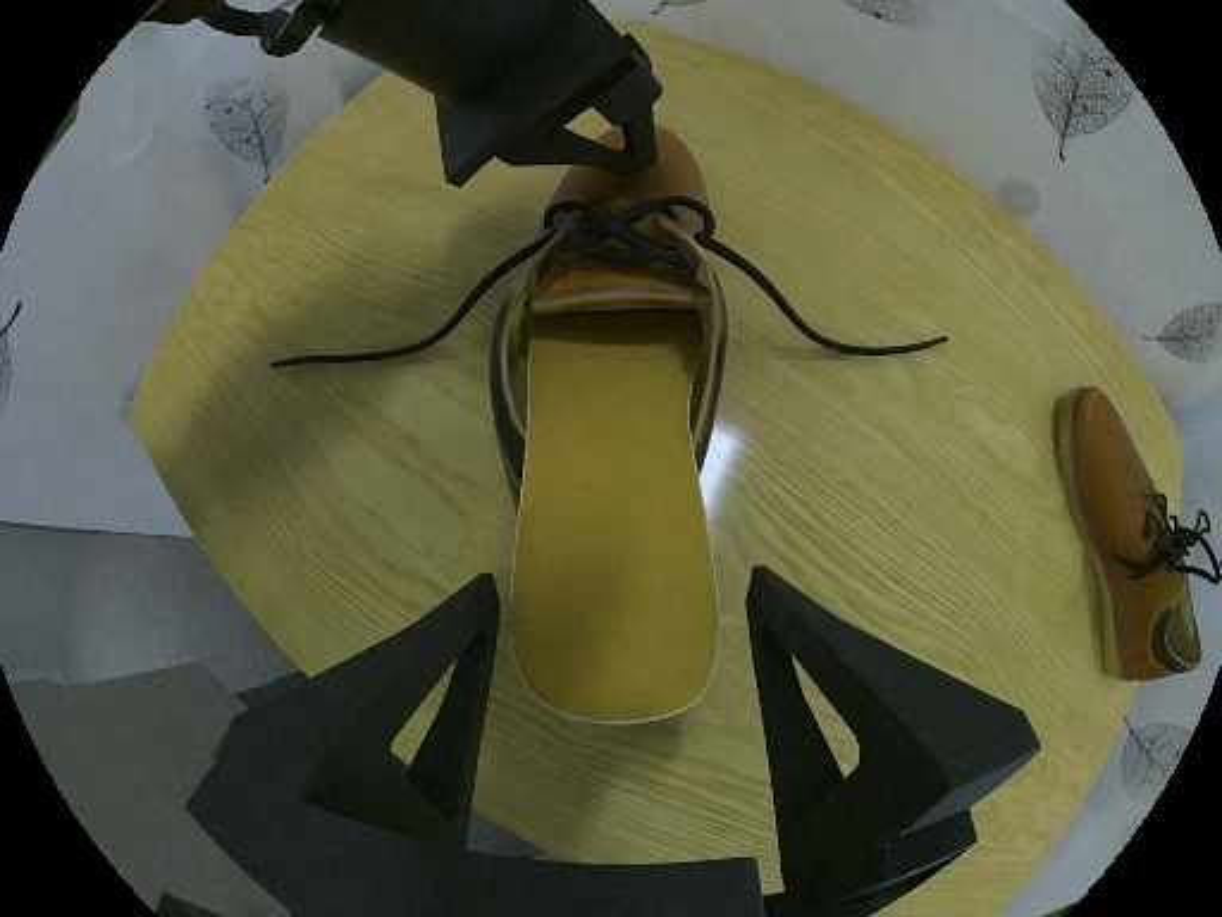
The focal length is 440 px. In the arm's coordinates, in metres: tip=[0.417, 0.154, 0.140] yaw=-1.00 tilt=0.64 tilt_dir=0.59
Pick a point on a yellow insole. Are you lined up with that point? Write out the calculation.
Yellow insole: pixel (631, 483)
Spot straight below the gripper: (623, 571)
Offset right in the image: about 0.003 m
Offset up in the image: about 0.029 m
Image right, in the arm's axes = (cos(yaw), sin(yaw)) = (cos(-1.00), sin(-1.00)) = (0.540, -0.841)
Image up, in the arm's axes = (-sin(yaw), cos(yaw)) = (0.841, 0.540)
Move = offset right * image right + offset up * image up = 0.003 * (0.540, -0.841) + 0.029 * (0.841, 0.540) = (0.026, 0.013) m
Target = tip + move = (0.417, 0.154) + (0.026, 0.013) = (0.443, 0.167) m
Length of the move = sqrt(0.026^2 + 0.013^2) = 0.029 m
Lined up (within 0.02 m)? 0.029 >= 0.02, so no
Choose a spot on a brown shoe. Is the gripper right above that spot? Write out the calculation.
Brown shoe: pixel (1096, 445)
Spot straight below the gripper: (623, 571)
Offset right in the image: about 0.326 m
Offset up in the image: about 0.052 m
Image right, in the arm's axes = (cos(yaw), sin(yaw)) = (cos(-1.00), sin(-1.00)) = (0.540, -0.841)
Image up, in the arm's axes = (-sin(yaw), cos(yaw)) = (0.841, 0.540)
Move = offset right * image right + offset up * image up = 0.326 * (0.540, -0.841) + 0.052 * (0.841, 0.540) = (0.220, -0.246) m
Target = tip + move = (0.417, 0.154) + (0.220, -0.246) = (0.637, -0.092) m
Length of the move = sqrt(0.220^2 + (-0.246)^2) = 0.330 m
Lined up (within 0.02 m)? 0.330 >= 0.02, so no
